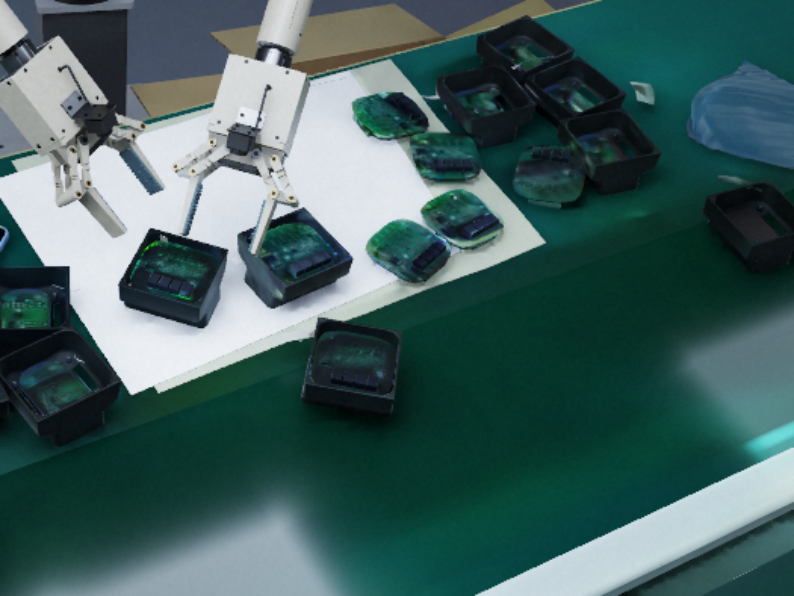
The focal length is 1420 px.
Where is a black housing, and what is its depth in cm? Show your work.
Position in the image: (731, 209)
Opposite edges: (726, 246), (781, 192)
Apparent size = √((781 − 726)² + (246 − 192)²) = 77 px
Actual size ≈ 9.1 cm
Distance = focal length × actual size / apparent size = 1420 × 9.1 / 77 = 167.8 cm
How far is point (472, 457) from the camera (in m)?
1.390
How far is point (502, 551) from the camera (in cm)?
131.6
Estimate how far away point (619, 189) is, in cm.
168.9
